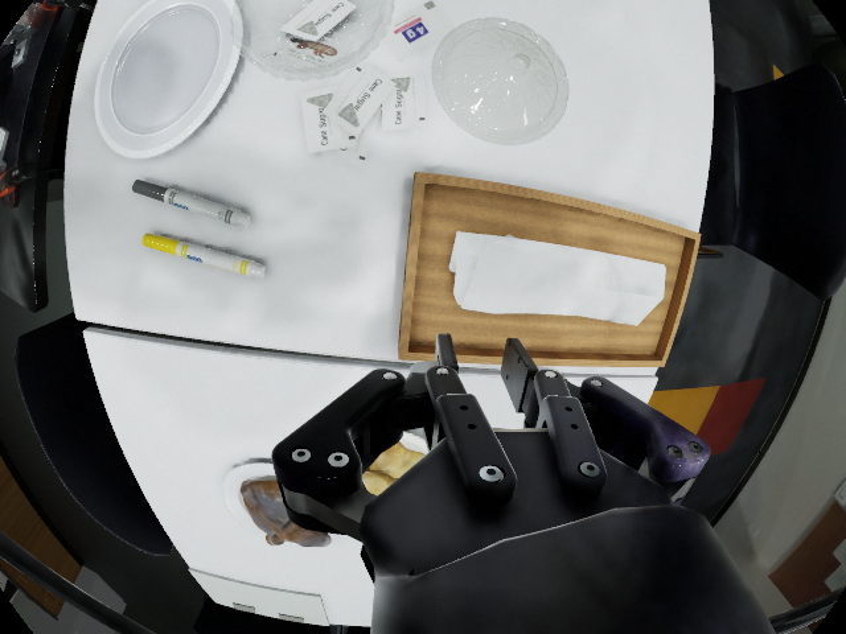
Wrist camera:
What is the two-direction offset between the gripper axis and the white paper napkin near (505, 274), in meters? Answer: It's 0.045 m right and 0.011 m up.
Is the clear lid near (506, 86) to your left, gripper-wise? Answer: No.
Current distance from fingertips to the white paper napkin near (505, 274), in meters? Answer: Approximately 0.137 m.
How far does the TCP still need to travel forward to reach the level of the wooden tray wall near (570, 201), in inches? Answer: Still 5.0 in.
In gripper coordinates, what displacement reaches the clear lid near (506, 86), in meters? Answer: The hand-frame displacement from the fingertips to the clear lid near (506, 86) is 0.038 m right, 0.166 m up and 0.110 m forward.
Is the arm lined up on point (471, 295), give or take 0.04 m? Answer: Yes.
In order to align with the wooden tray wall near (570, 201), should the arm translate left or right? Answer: The wooden tray wall near (570, 201)? right.
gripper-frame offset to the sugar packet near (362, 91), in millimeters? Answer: Shift 75 mm left, 166 mm up and 132 mm forward.
